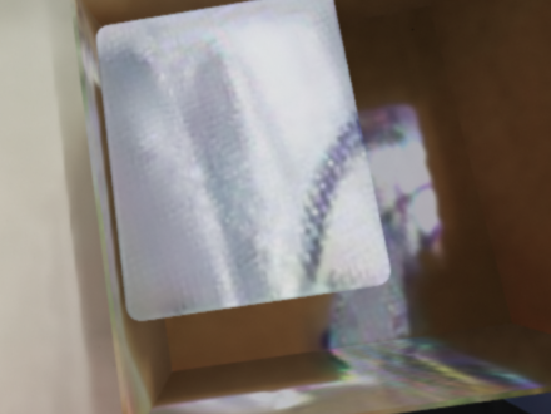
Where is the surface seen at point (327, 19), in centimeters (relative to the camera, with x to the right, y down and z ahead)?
(3.9, -15.5, 40.1)

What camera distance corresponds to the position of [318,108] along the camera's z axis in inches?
15.51

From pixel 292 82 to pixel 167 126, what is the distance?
10.7 cm

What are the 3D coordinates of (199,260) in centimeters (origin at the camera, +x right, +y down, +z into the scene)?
(-6.2, 3.9, 37.5)

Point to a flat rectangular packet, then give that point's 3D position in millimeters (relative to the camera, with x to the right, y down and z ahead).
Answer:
[237, 97], at (-34, -90, 389)

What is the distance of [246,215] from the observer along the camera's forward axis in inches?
15.02

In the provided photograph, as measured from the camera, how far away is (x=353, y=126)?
1.296 feet

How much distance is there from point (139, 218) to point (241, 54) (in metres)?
0.157

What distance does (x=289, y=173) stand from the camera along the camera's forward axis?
15.25 inches

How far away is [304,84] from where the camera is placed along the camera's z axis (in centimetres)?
39.5

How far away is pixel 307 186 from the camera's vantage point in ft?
1.272

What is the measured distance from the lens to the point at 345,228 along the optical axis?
0.387 metres

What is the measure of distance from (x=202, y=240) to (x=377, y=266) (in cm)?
13.3

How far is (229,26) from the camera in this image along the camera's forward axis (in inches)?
15.48

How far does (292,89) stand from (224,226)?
122 mm
